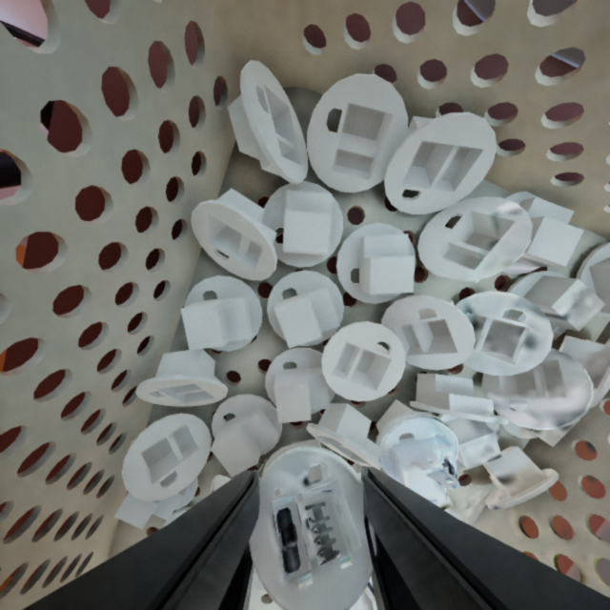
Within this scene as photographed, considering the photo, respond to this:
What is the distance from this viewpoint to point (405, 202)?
0.292 ft

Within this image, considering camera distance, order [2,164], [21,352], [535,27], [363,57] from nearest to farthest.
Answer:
[535,27]
[363,57]
[21,352]
[2,164]

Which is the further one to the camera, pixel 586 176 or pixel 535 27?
pixel 586 176

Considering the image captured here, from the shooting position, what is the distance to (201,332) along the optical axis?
0.087m

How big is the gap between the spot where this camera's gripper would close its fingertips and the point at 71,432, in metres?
0.074

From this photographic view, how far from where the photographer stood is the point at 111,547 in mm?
126

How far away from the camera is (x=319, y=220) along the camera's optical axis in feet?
0.264

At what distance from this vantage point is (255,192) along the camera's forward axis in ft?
0.310

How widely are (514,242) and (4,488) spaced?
15.4 cm

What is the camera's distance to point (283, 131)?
8.3 centimetres

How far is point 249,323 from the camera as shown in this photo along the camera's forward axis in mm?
97

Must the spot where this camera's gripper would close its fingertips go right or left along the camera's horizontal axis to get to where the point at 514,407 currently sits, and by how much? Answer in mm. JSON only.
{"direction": "right", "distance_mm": 88}

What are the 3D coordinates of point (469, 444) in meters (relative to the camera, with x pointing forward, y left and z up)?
(0.098, -0.070, -0.060)

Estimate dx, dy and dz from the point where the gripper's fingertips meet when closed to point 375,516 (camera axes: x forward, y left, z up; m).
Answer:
(-0.017, -0.013, 0.011)

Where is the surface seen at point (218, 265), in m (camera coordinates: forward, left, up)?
(0.100, 0.037, 0.017)

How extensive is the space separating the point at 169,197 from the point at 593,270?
0.182 m

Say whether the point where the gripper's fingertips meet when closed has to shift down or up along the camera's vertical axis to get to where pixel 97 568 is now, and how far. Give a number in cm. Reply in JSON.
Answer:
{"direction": "up", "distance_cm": 2.4}

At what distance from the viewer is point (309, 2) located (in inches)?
2.43

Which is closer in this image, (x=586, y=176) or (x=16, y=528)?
(x=586, y=176)

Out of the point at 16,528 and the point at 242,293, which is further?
the point at 16,528

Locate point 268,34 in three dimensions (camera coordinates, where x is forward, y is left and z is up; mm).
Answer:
(69, 11, 81)

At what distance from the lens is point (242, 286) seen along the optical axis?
97 millimetres

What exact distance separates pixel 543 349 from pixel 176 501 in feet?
0.552

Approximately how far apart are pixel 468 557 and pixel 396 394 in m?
0.087

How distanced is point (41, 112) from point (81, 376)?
0.240m

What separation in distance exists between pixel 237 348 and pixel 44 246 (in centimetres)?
9.5

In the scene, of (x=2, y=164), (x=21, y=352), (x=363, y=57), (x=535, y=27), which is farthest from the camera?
(x=2, y=164)
